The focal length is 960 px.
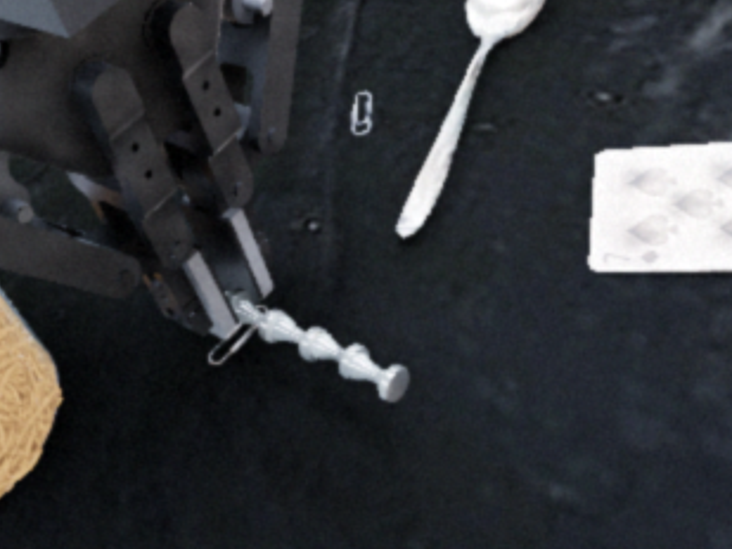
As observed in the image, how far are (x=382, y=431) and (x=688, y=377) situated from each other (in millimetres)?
84

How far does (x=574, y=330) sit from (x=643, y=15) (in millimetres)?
161

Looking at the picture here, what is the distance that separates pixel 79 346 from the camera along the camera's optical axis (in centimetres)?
33.7

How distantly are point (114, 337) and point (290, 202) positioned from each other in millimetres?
84

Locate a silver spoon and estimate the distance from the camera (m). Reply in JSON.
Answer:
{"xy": [505, 3], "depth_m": 0.417}

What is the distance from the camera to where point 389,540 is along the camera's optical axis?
261mm

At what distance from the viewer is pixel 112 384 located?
0.321m

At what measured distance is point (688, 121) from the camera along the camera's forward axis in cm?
34.6

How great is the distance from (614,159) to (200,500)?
0.586 ft

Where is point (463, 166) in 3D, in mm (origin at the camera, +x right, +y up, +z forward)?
(34, 39, 356)

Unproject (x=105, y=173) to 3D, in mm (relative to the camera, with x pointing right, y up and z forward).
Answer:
(-67, 26, 239)

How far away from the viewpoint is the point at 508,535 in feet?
0.838

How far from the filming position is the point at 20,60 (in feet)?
0.679

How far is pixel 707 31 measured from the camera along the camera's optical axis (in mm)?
377

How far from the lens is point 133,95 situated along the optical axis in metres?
0.225
